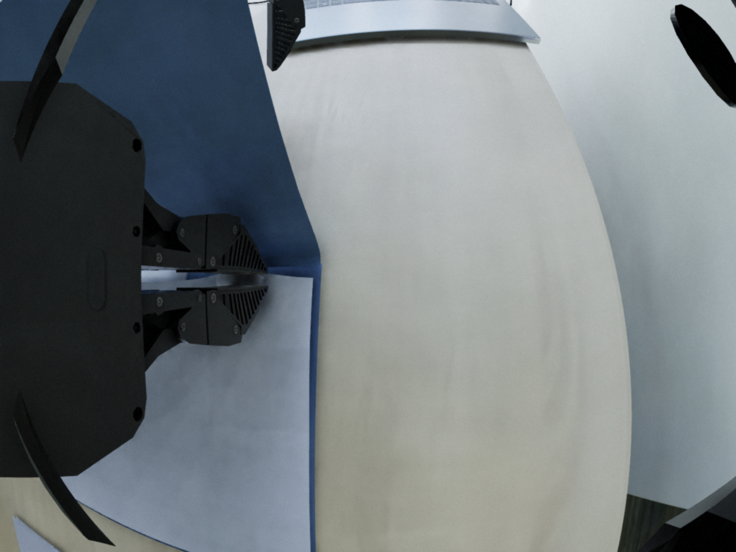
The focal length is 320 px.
1. Is the spot at (503,219) more distant from the camera than 15 cm?
Yes.
2. What's farther from the viewpoint: the spot at (228,360) or the spot at (317,142)?
The spot at (317,142).
3. how far is the spot at (271,179) from the spot at (503,219) in real life
[centimetres]
17 cm.
4. Between the spot at (228,360) and the spot at (259,505), how far is it? [centimetres]
10 cm.
5. Is the spot at (322,302) more remote from the camera than the spot at (271,179)?
Yes.
6. So how far is the spot at (322,302) from the spot at (498,371)? [centimetres]
13 cm.
7. In this picture, how far from the camera is the spot at (259,505)? [centimetres]
17 cm.
